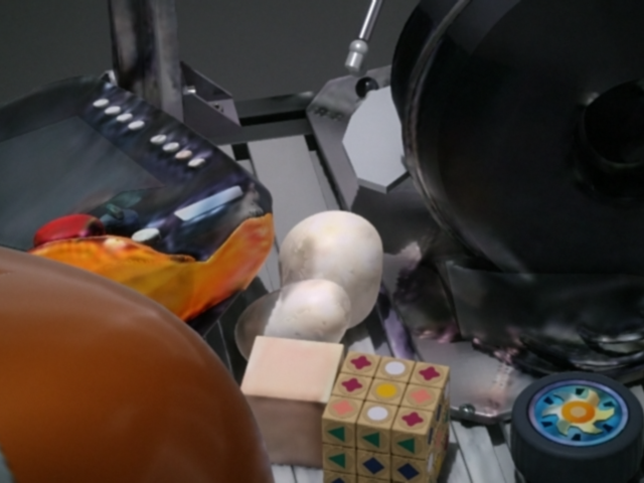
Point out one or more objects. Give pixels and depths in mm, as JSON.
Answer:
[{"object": "wooden puzzle cube", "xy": [392, 413], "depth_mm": 1506}, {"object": "black round puck", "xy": [577, 444], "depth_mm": 1522}]

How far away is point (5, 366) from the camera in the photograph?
2.137ft

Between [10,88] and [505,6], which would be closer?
[505,6]

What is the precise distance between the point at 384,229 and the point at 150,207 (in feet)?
0.612

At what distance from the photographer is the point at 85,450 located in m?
0.641

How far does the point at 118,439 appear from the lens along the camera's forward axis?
647mm

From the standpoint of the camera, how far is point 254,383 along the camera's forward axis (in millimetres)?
1537

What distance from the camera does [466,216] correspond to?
161.3 centimetres

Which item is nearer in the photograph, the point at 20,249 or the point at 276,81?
the point at 20,249

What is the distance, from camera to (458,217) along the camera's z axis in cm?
161.3

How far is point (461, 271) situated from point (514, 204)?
0.176 ft

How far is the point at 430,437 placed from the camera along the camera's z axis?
1.505m

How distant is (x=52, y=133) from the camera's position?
5.588 feet

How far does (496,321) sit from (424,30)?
0.165 m

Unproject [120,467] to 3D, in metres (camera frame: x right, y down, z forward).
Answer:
(-0.044, 0.049, 0.644)

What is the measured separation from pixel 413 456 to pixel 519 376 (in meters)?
0.116

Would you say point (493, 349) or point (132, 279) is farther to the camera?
point (493, 349)

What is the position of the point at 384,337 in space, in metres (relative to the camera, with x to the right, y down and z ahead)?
(0.035, 0.054, 1.659)
